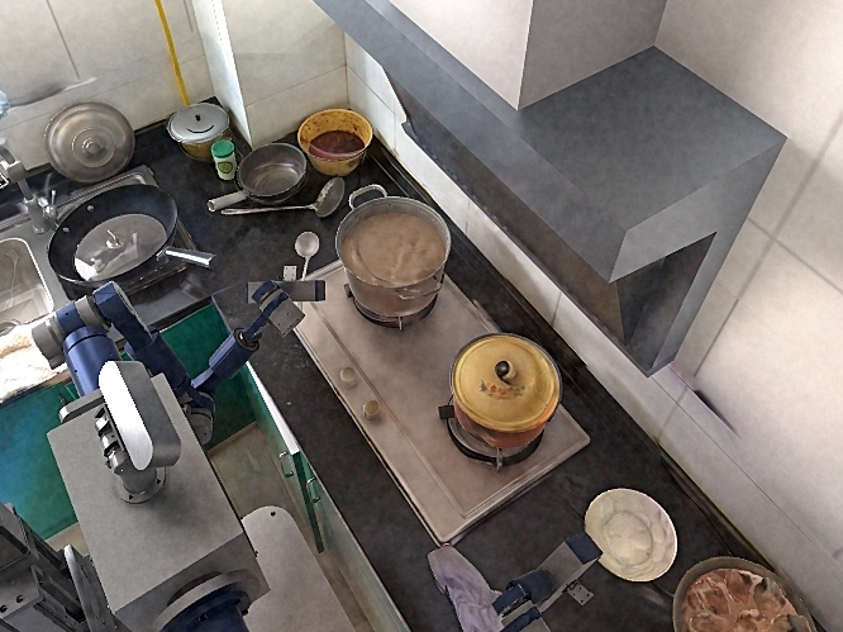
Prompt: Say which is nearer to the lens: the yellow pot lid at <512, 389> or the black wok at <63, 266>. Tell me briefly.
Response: The yellow pot lid is nearer.

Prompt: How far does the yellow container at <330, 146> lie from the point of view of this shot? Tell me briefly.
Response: About 7.1 feet.

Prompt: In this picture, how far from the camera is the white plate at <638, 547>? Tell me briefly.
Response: Approximately 4.7 feet.

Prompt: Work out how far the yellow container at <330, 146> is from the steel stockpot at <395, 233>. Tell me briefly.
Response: roughly 1.6 feet

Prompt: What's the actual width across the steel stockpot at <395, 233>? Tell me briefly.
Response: 0.8 feet or so.

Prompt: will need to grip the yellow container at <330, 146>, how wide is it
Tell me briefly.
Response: 0.7 feet or so.

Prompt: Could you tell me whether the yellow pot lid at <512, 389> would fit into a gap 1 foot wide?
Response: Yes

